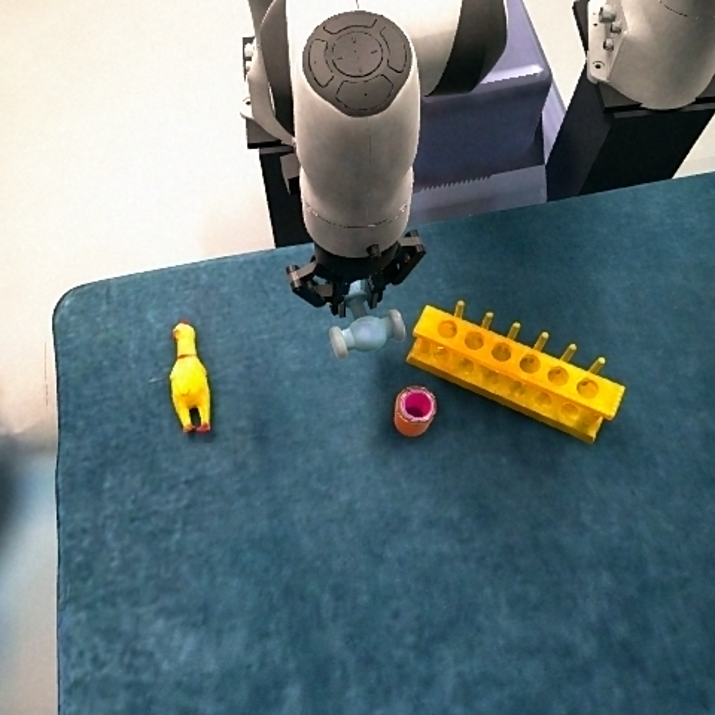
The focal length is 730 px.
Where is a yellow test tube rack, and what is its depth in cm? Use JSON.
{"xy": [542, 393], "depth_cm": 86.1}
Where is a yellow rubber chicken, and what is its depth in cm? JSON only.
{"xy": [191, 376], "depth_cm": 89.3}
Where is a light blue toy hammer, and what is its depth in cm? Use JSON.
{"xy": [368, 328], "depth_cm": 73.4}
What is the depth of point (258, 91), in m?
1.002
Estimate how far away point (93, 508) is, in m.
0.872
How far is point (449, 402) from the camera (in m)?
0.880
